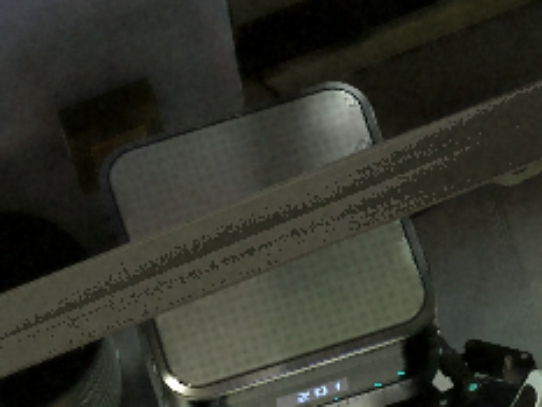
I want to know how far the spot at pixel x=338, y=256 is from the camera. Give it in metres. About 2.64 metres
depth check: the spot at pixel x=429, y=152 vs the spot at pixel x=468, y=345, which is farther The spot at pixel x=468, y=345
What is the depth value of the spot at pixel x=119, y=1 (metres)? About 2.76 metres
